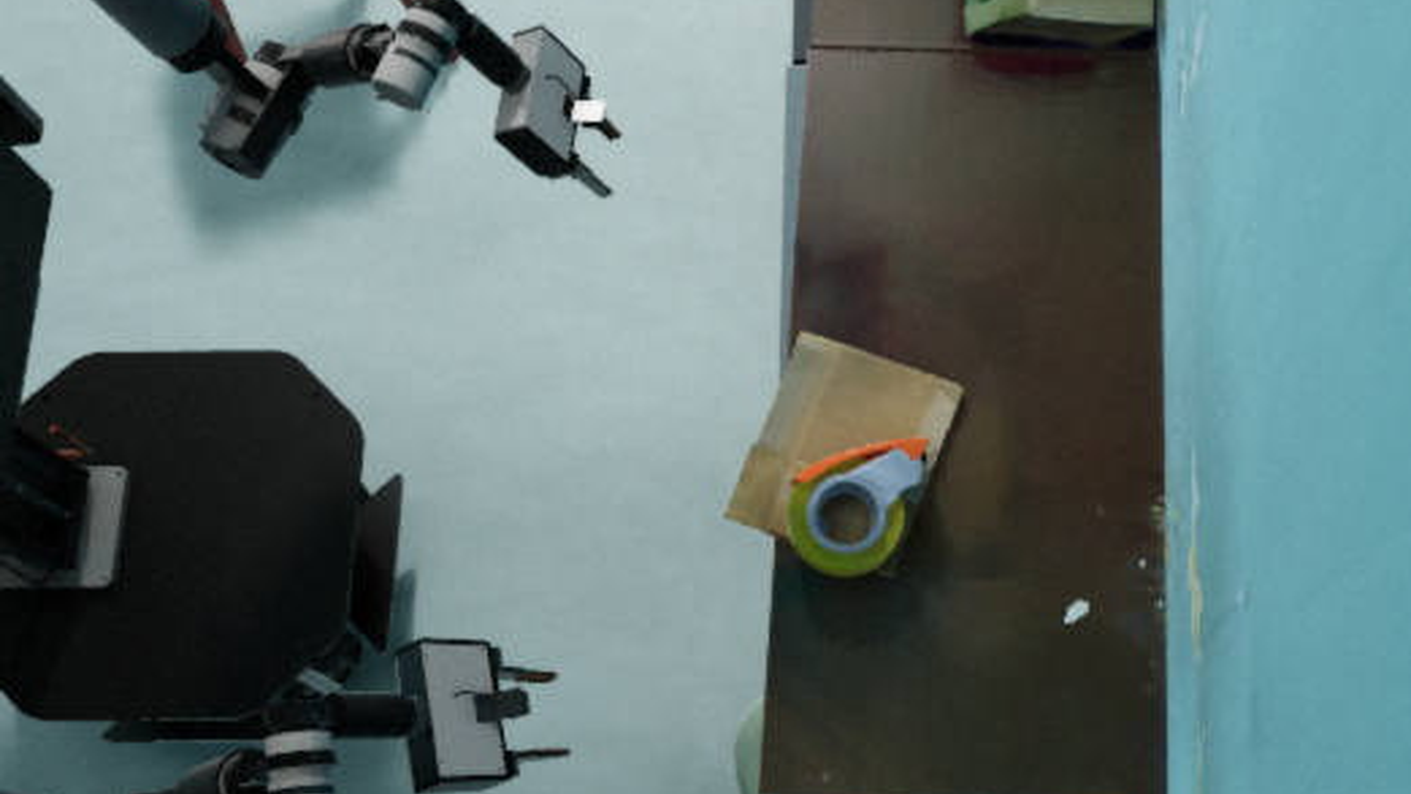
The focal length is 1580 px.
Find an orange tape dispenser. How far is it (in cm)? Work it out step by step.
Location: (908, 456)
Opposite edges: (847, 453), (883, 560)
Size in pixels = sqrt((883 - 847)^2 + (560 - 453)^2) = 113 px
Actual size ≈ 11.8 cm
Distance from the camera = focal length * actual size / size in pixels = 1580 * 11.8 / 113 = 165.0 cm
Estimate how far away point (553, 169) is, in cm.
177.5
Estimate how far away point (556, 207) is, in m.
2.653
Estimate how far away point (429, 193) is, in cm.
266.3
